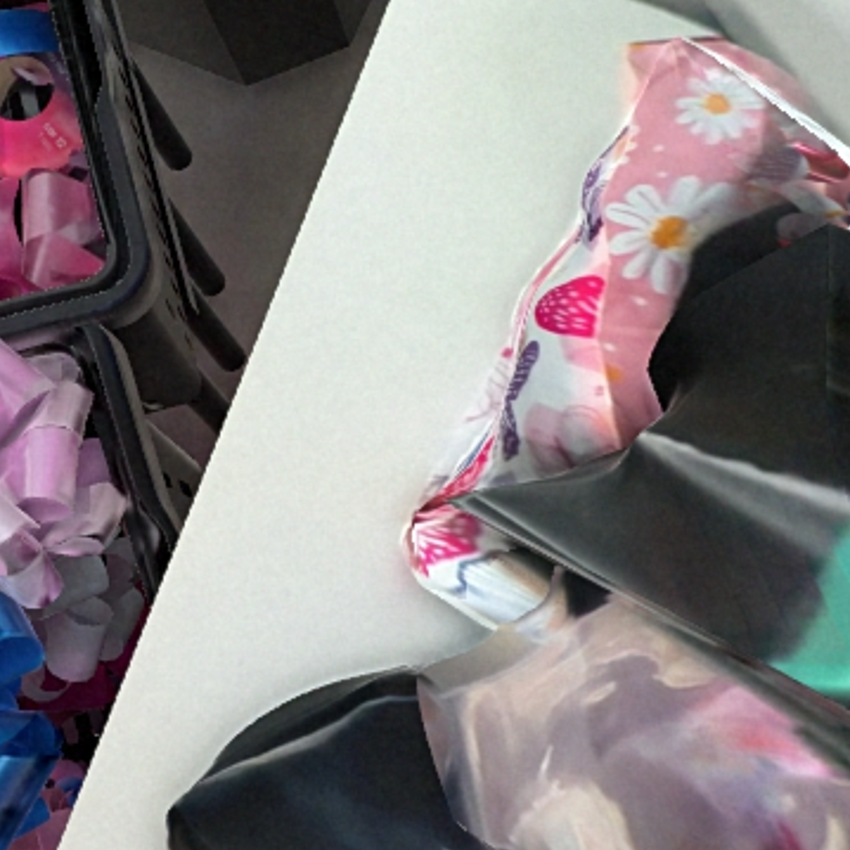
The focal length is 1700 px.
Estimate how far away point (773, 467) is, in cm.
47.7
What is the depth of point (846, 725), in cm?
47.6
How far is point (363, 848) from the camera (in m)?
0.481
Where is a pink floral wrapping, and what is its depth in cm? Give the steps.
Pixel: (652, 221)
Edge pixels: (464, 612), (798, 111)
Apparent span = √((798 - 464)² + (612 - 111)²) = 602 px
Physical span ≈ 18.9 cm
Depth = focal length · physical span / apparent span = 1700 · 18.9 / 602 = 53.4 cm
